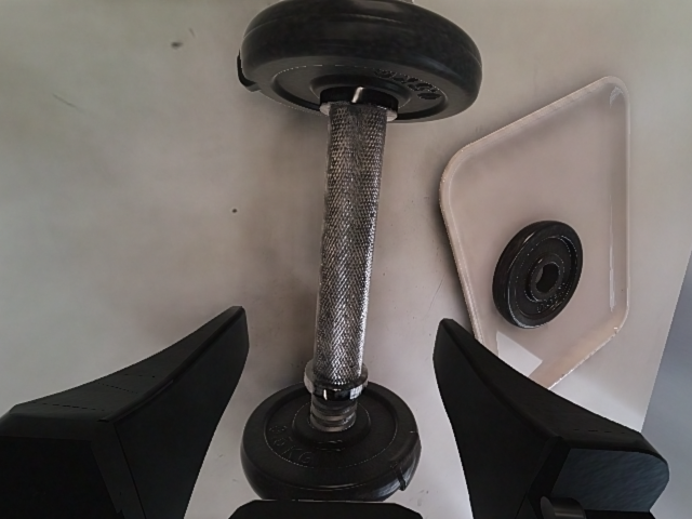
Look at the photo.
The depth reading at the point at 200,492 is 8.1 in.
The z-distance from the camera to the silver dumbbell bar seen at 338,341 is 5.6 in.
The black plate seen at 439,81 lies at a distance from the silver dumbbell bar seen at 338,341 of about 4.3 in.
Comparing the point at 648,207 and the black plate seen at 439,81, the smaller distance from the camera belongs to the black plate seen at 439,81.
